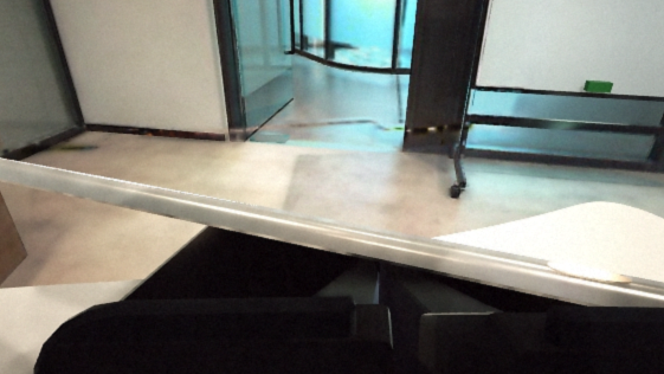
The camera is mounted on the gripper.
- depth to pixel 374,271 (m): 0.09
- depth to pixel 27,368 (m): 0.22
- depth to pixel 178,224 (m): 1.60
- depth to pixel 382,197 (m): 1.81
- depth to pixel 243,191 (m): 1.85
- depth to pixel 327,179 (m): 1.97
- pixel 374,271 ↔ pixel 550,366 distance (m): 0.06
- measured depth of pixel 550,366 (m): 0.03
